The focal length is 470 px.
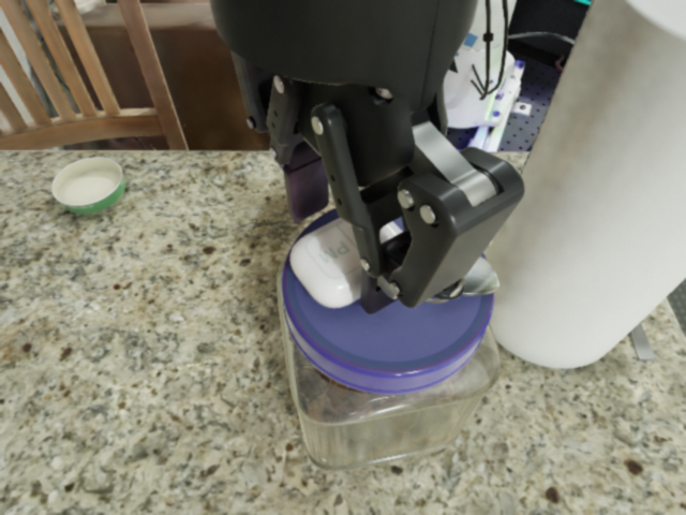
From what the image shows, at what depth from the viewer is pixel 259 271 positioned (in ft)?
1.52

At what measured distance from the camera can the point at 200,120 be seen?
1.50 metres

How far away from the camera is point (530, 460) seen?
36.1 cm

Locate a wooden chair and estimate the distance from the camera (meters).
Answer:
[38,135], 0.966 meters

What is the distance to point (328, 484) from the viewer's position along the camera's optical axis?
351mm

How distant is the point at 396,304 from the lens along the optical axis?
0.24 meters

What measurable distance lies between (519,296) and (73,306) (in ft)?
1.29

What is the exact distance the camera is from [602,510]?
0.34 meters

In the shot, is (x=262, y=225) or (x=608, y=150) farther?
(x=262, y=225)

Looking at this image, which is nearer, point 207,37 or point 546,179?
point 546,179

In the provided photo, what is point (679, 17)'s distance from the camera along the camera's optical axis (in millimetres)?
201

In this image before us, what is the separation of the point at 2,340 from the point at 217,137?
1237 millimetres

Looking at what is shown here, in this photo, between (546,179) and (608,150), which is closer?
(608,150)

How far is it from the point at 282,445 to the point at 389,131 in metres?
0.30

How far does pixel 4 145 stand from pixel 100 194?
0.62 m

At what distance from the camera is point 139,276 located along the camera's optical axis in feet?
1.51

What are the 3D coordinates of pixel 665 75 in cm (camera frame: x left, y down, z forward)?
(-14.0, -7.9, 20.5)

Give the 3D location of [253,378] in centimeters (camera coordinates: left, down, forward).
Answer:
(7.6, 10.2, 39.9)
